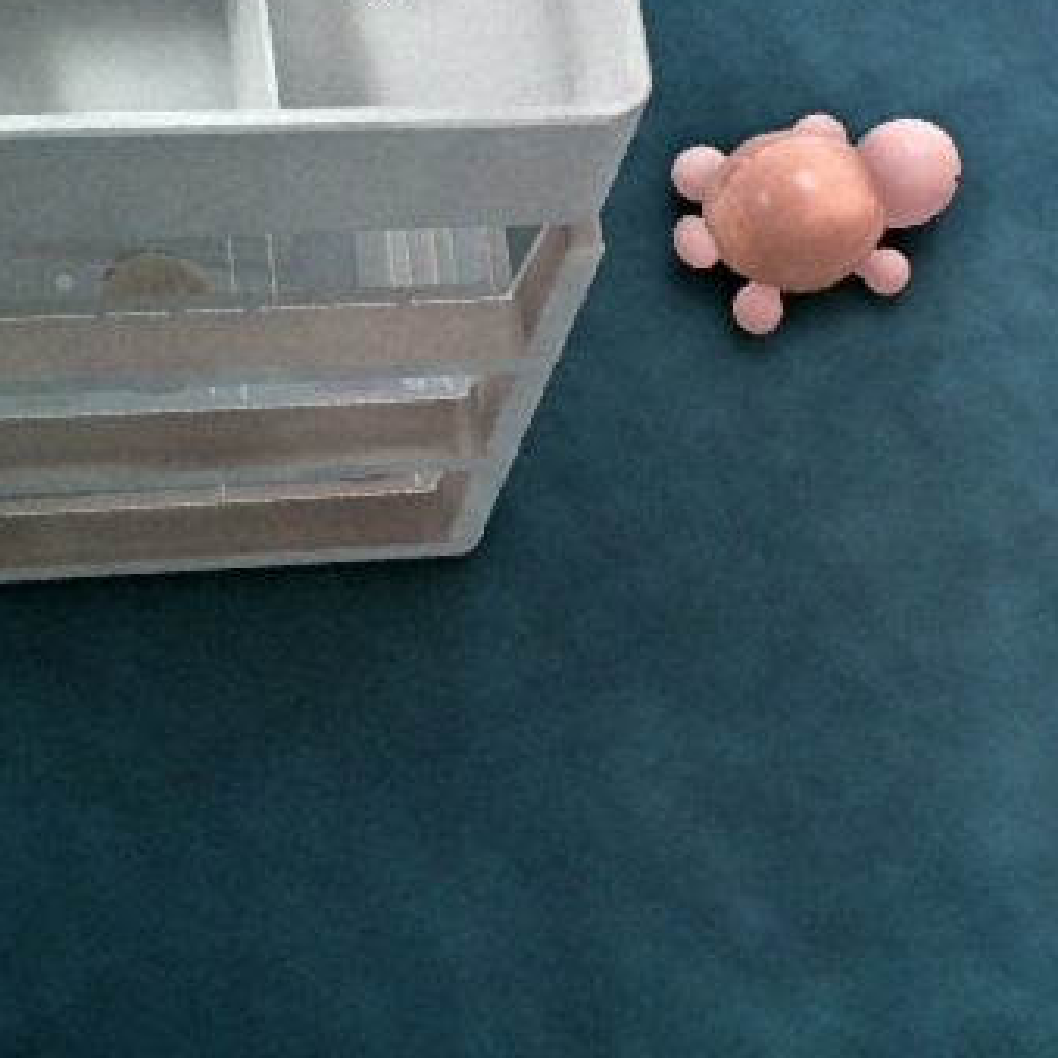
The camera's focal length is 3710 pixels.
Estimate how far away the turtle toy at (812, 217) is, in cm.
107.7
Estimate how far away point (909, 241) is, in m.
1.08
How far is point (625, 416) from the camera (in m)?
1.03
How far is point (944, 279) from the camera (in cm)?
107.5
